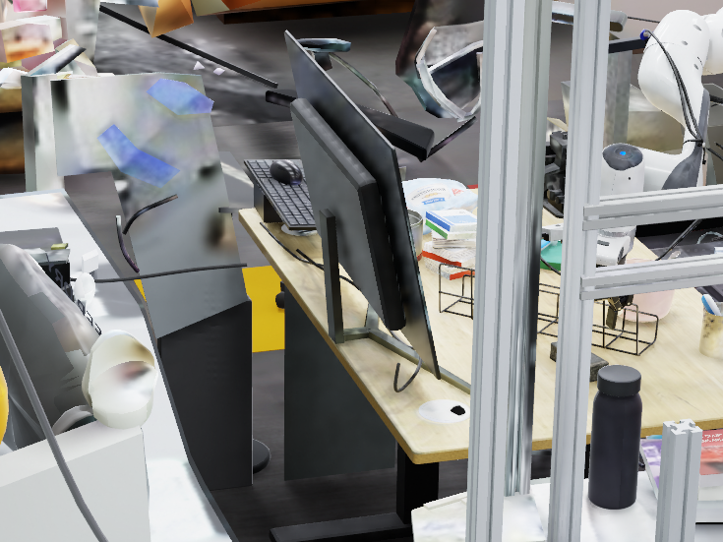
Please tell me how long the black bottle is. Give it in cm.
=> 24
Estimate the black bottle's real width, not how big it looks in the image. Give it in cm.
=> 8
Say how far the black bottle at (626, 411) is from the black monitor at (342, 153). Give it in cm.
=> 71
